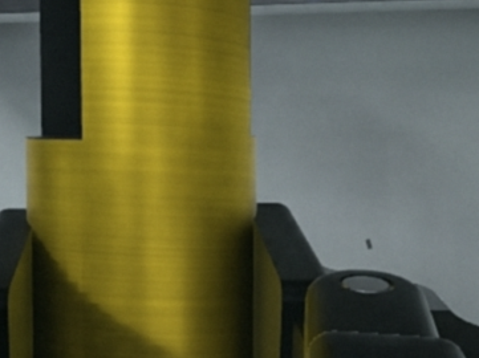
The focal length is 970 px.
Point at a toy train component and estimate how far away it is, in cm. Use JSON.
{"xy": [145, 224], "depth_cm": 12.0}
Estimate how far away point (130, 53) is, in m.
0.12
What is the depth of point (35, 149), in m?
0.13
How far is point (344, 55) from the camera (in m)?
0.26
